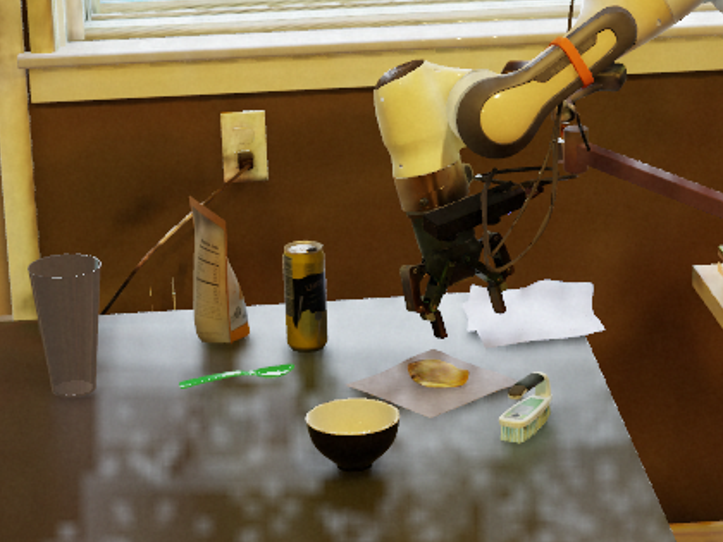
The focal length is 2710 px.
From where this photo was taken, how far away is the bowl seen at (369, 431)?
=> approx. 336 centimeters
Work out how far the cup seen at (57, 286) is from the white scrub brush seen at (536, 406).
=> approx. 64 centimeters
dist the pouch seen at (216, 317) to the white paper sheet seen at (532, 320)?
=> approx. 44 centimeters
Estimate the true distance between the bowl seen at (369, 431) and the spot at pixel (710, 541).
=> approx. 147 centimeters
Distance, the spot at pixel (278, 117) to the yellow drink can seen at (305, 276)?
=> approx. 78 centimeters
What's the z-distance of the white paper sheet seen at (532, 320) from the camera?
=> approx. 377 centimeters
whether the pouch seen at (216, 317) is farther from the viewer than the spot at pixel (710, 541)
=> no
